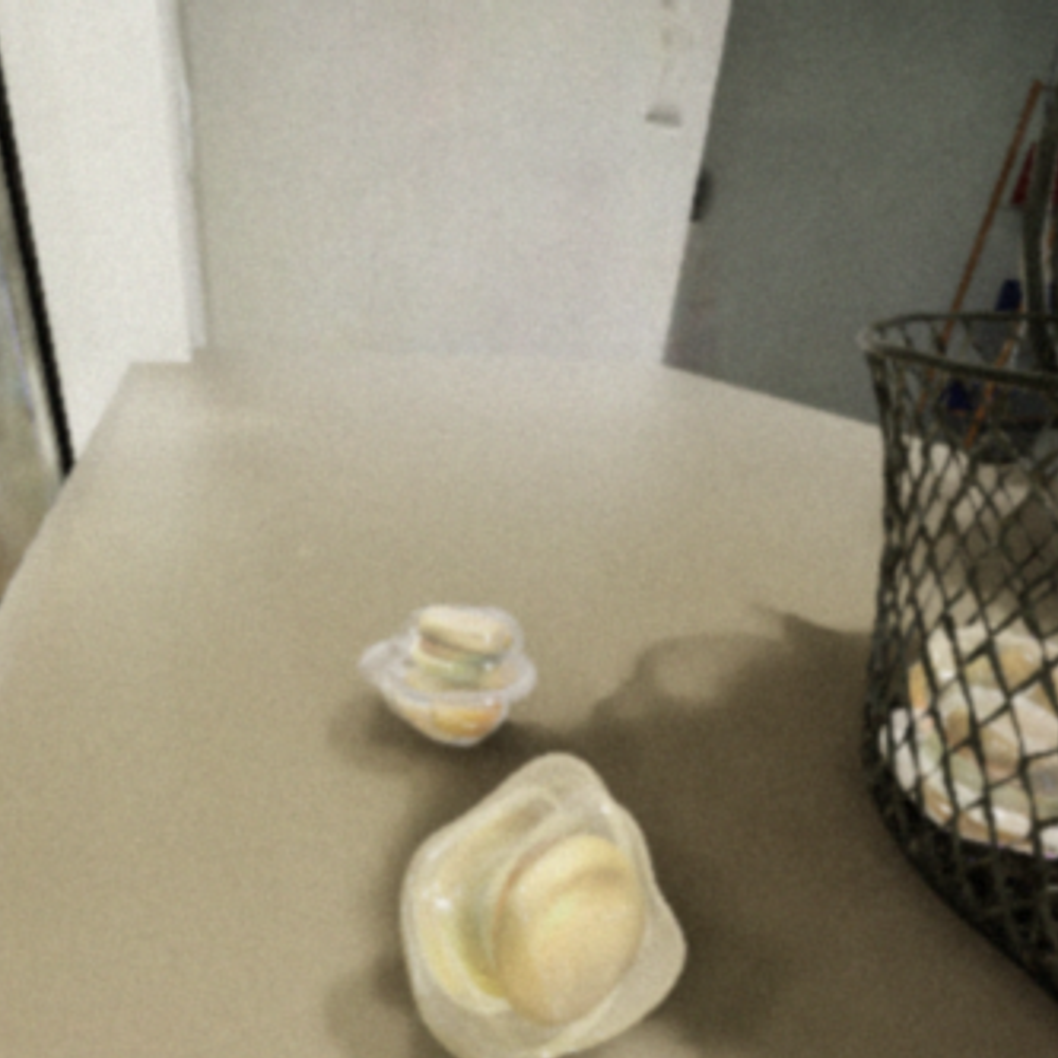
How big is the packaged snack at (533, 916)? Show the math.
Real size ~ 4.0 cm
Edge pixels: (409, 972), (650, 864)
Size in pixels = sqrt((650 - 409)**2 + (972 - 864)**2) = 264 px
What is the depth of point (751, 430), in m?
0.589
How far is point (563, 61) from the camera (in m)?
1.275
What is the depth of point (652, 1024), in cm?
12.1
